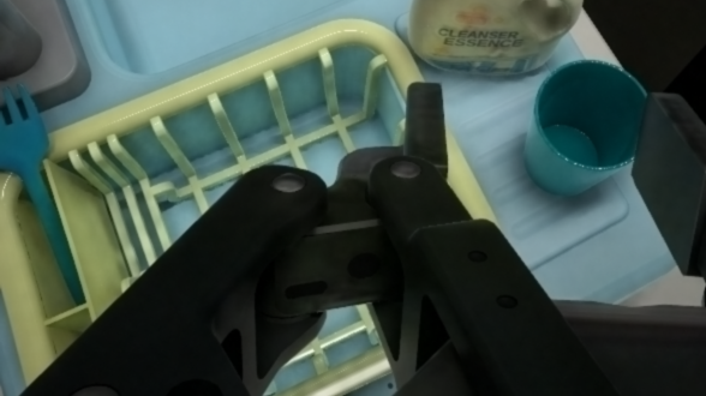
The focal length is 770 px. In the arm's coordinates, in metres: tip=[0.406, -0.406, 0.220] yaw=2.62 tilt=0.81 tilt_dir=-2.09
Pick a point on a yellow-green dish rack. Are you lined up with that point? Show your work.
Yellow-green dish rack: pixel (30, 304)
Where the gripper would land, going straight down: (452, 272)
Offset right in the picture: about -0.163 m
Offset up in the picture: about -0.030 m
Picture right, in the arm's axes = (cos(yaw), sin(yaw)) = (cos(2.62), sin(2.62)) = (-0.867, 0.498)
Picture up, in the arm's axes = (-sin(yaw), cos(yaw)) = (-0.498, -0.867)
Move = offset right * picture right + offset up * picture up = -0.163 * (-0.867, 0.498) + (-0.030) * (-0.498, -0.867) = (0.156, -0.055) m
Target = tip + move = (0.406, -0.406) + (0.156, -0.055) = (0.562, -0.461) m
Distance to move = sqrt(0.156^2 + (-0.055)^2) = 0.165 m
Lined up (within 0.02 m)? 0.165 >= 0.02, so no
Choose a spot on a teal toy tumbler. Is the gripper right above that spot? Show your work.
Teal toy tumbler: pixel (582, 138)
Where the gripper would land, going straight down: (452, 272)
Offset right in the picture: about 0.047 m
Offset up in the picture: about 0.047 m
Picture right, in the arm's axes = (cos(yaw), sin(yaw)) = (cos(2.62), sin(2.62)) = (-0.867, 0.498)
Picture up, in the arm's axes = (-sin(yaw), cos(yaw)) = (-0.498, -0.867)
Move = offset right * picture right + offset up * picture up = 0.047 * (-0.867, 0.498) + 0.047 * (-0.498, -0.867) = (-0.064, -0.017) m
Target = tip + move = (0.406, -0.406) + (-0.064, -0.017) = (0.342, -0.423) m
Distance to move = sqrt((-0.064)^2 + (-0.017)^2) = 0.066 m
Lined up (within 0.02 m)? 0.066 >= 0.02, so no
